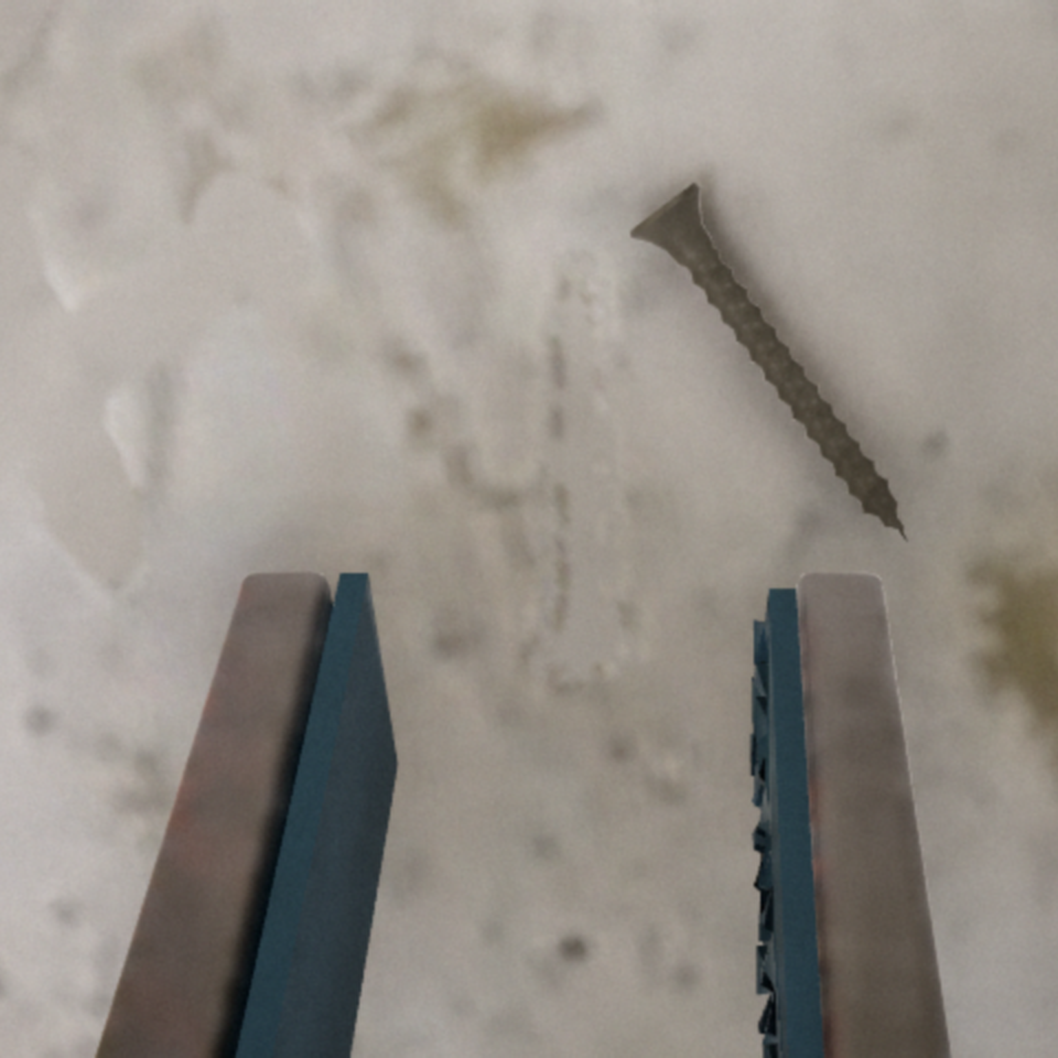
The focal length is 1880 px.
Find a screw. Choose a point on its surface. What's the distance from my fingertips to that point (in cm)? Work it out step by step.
Where the fingertips would meet: pixel (568, 671), depth ≈ 13.9 cm
Screw: pixel (679, 225), depth ≈ 16.8 cm
Forward = object depth - fingertip depth = 16.8 - 13.9 = 2.9 cm
Right of the fingertips ≈ 0.8 cm
Down from the fingertips ≈ -3.8 cm
Distance = √(forward² + right² + down²) = √(2.9² + 0.8² + (-3.8)²) = 4.8 cm
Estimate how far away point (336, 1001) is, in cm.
12.1
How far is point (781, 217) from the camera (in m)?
0.173
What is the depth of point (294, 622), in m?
0.129
